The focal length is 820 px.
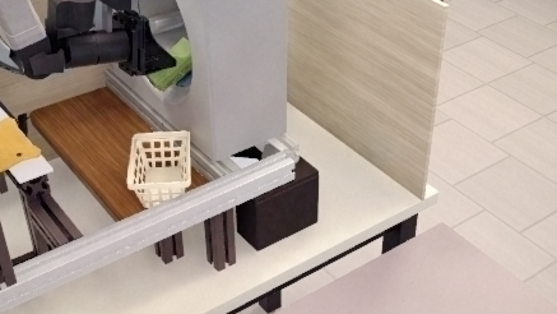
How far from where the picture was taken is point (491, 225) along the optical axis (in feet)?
8.710

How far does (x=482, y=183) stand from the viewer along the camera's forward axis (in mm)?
2836

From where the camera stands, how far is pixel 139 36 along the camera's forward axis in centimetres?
138.4

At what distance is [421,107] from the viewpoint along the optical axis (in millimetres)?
1497

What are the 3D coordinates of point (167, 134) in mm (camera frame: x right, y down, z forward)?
(-194, -39, 1451)

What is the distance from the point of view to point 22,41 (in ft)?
4.146

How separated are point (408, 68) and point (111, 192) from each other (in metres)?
0.570

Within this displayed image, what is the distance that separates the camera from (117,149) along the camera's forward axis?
1.518 meters

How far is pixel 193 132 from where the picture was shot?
1445mm

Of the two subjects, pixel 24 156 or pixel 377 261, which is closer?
pixel 24 156

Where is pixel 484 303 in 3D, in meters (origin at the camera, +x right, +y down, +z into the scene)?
(0.349, 0.247, 1.373)

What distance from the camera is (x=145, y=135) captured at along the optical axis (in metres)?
1.450

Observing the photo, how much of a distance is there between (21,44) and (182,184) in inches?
12.82

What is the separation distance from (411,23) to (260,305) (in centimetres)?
118.1

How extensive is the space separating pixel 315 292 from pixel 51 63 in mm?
570

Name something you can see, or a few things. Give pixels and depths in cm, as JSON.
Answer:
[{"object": "cream plastic basket", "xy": [158, 180], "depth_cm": 144.0}]

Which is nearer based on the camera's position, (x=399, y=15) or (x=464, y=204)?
(x=399, y=15)

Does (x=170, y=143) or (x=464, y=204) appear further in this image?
(x=464, y=204)
